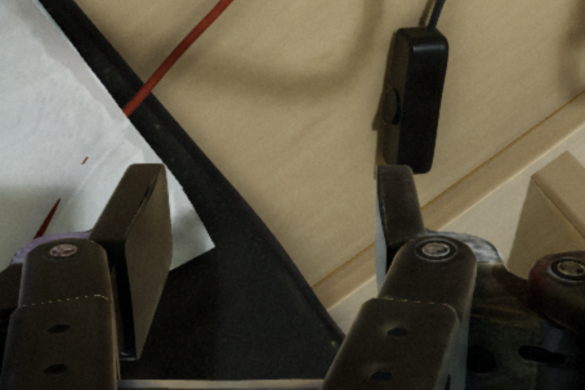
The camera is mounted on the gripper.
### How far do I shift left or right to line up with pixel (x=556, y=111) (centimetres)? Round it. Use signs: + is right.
+11

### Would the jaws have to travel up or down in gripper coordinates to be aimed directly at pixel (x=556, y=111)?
down

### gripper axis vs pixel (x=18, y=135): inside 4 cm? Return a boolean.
false

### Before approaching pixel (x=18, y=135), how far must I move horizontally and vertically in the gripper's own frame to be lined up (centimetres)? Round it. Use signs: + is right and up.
(-10, -3)

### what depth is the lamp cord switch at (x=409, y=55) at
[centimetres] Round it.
33

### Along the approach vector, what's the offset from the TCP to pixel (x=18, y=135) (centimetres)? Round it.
13

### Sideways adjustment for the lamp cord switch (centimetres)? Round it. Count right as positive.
+4

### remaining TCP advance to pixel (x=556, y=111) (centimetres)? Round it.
20

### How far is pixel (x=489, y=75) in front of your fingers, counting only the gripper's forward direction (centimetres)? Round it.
18

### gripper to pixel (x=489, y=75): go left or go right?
right

